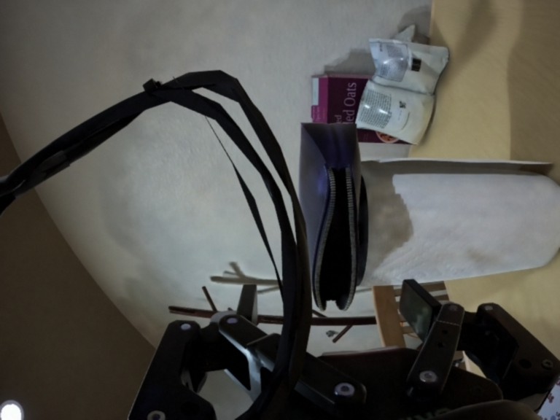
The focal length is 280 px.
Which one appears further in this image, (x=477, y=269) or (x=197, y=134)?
(x=197, y=134)

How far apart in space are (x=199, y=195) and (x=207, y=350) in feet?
3.149

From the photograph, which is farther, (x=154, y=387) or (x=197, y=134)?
(x=197, y=134)

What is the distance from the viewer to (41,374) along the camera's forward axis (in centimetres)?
95.2

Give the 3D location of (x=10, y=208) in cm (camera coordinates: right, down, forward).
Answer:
(-131.0, -0.5, 90.8)

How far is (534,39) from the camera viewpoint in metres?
0.223

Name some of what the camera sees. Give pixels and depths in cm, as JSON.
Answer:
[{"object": "zipper pouch", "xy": [324, 171], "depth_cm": 20.3}, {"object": "white plastic snack bag", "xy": [409, 56], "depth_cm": 51.4}]

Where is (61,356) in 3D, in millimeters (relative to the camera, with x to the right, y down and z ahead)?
(-1305, 878, 1143)

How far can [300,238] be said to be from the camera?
0.069m

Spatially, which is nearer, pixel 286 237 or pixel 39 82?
pixel 286 237

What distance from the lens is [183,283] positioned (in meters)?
1.422

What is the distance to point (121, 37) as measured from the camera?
63.6 cm

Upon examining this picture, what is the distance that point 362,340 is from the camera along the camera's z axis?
1.730m

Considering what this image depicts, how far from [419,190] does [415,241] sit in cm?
4.6

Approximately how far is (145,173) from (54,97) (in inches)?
19.68

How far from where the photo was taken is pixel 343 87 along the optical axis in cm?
65.8

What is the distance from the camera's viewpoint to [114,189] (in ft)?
3.372

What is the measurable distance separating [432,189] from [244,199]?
2.701ft
